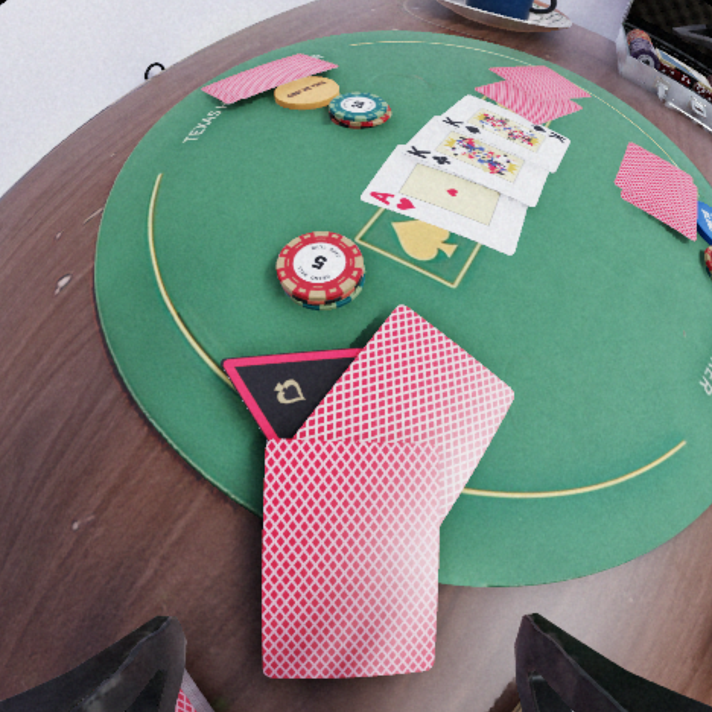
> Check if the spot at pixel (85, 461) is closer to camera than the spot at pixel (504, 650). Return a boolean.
false
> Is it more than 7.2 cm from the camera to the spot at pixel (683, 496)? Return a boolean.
true
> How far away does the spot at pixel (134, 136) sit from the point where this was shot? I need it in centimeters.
26.6 cm
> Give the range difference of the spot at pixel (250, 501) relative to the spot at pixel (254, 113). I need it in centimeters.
-11.6 cm
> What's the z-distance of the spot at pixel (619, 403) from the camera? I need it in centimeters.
16.7 cm
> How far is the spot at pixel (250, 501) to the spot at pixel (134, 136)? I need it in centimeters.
29.4 cm
